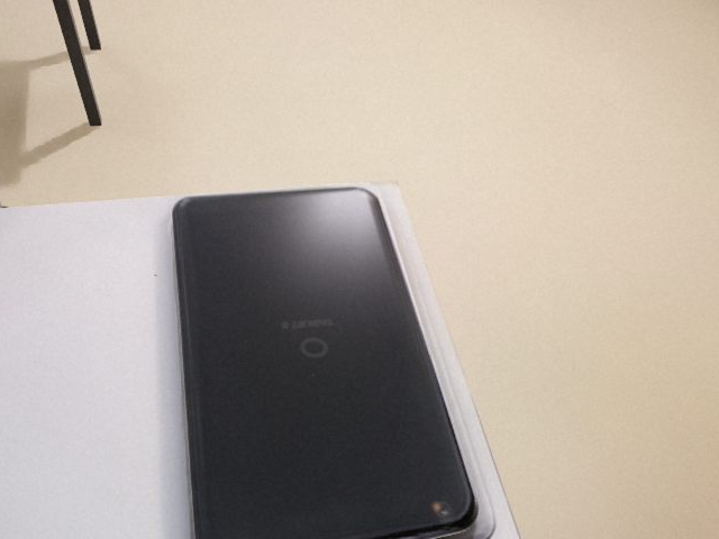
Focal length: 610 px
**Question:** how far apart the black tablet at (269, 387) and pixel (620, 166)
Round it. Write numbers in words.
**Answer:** One hundred forty-nine centimetres

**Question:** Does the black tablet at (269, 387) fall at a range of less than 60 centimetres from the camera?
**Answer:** Yes

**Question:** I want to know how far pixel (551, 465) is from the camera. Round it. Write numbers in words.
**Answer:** One hundred nine centimetres

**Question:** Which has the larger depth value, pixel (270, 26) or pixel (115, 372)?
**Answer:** Pixel (270, 26)

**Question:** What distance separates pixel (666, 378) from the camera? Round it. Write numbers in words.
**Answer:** One hundred twenty-two centimetres

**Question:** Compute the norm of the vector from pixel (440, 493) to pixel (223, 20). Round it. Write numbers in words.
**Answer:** One hundred sixty-seven centimetres

